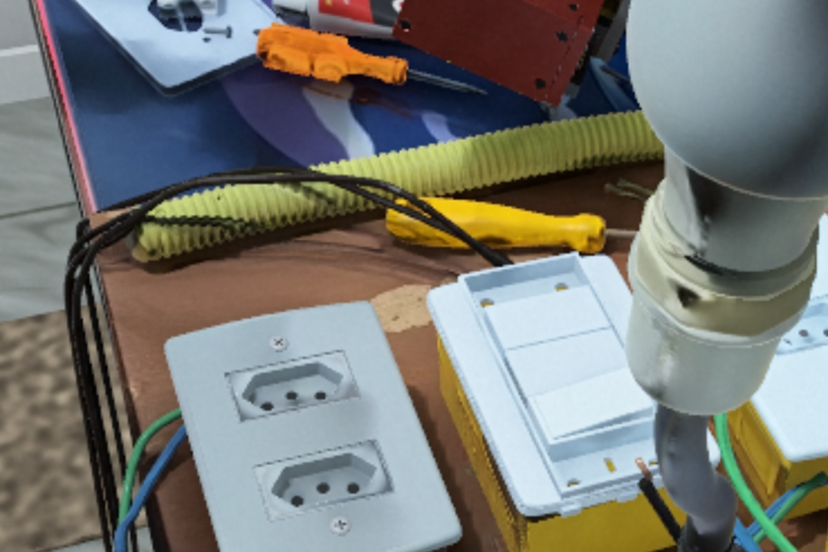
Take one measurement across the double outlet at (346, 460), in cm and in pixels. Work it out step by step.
Actual span ~ 7.8 cm
Edge pixels: (206, 499), (426, 438)
Apparent span = sqrt((426 - 206)**2 + (499 - 438)**2) = 228 px
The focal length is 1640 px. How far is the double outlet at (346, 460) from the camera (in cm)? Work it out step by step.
Distance from the camera = focal length * actual span / apparent span = 1640 * 7.8 / 228 = 56.1 cm
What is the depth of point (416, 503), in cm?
56.5
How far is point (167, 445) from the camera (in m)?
0.63
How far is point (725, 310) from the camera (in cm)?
34.2
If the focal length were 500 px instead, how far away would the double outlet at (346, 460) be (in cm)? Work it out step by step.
Distance from the camera = focal length * actual span / apparent span = 500 * 7.8 / 228 = 17.1 cm
